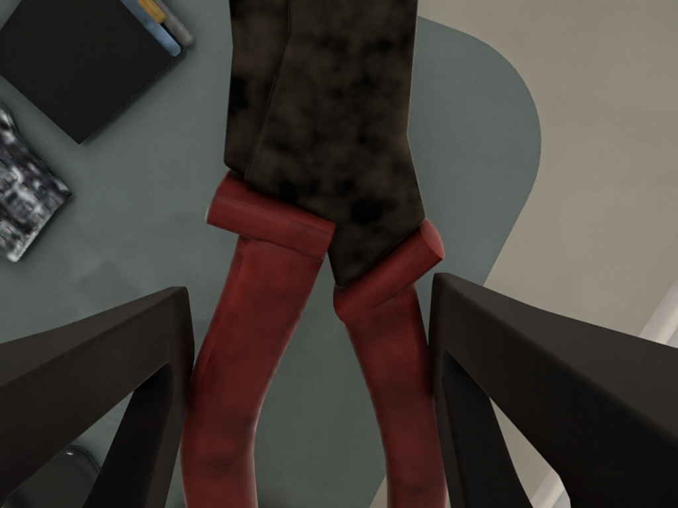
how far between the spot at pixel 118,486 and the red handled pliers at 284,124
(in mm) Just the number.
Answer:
55
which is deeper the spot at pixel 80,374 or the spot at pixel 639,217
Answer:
spot at pixel 639,217
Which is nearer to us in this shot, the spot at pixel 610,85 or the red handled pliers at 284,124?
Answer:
red handled pliers at 284,124
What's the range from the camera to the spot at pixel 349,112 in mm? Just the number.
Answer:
86
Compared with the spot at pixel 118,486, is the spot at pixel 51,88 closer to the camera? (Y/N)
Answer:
N
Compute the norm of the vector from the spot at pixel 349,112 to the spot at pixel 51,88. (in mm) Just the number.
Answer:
91
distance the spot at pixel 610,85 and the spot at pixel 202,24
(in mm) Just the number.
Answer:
95
